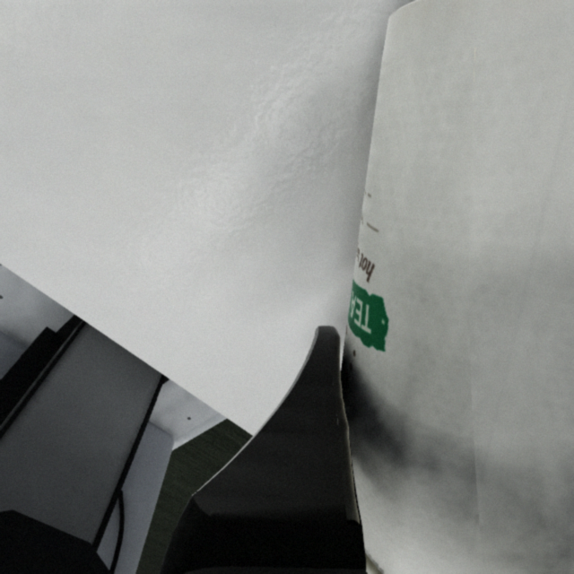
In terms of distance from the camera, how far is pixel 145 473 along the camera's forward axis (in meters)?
0.68

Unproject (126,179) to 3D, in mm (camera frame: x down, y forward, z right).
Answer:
(-35, 128, -53)

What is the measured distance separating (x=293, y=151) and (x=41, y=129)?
7.8cm

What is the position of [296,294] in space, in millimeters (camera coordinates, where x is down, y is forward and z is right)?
(3, 151, 4)

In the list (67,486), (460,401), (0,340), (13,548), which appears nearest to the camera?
(460,401)

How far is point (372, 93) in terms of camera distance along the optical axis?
4.34 inches

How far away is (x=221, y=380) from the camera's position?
7.11 inches

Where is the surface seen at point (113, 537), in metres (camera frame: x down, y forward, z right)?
(0.378, 0.585, -0.262)

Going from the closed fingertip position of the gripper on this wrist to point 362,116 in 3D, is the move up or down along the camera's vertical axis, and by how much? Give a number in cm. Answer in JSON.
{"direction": "up", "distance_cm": 7.1}

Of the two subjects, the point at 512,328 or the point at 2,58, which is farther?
the point at 2,58

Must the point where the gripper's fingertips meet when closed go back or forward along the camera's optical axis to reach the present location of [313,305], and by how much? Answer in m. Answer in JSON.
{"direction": "forward", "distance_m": 0.042}

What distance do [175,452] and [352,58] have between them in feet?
5.41

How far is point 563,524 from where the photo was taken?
6.6cm

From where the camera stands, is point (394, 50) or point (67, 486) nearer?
point (394, 50)

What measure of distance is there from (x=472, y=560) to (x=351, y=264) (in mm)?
92

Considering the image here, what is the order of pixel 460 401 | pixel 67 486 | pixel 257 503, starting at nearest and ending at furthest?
pixel 257 503
pixel 460 401
pixel 67 486

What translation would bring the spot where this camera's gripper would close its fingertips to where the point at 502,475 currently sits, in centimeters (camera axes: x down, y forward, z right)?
(1.2, -4.5, -1.3)

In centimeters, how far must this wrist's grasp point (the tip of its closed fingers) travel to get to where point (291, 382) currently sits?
8.6

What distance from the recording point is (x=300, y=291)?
150 millimetres

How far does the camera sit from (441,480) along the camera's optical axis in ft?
0.24

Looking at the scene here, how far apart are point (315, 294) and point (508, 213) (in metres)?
0.10

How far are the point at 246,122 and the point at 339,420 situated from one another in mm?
91

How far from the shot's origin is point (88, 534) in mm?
447

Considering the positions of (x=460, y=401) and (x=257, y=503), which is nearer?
(x=257, y=503)

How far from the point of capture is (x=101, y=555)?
0.56 m

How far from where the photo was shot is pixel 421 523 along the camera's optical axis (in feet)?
0.26
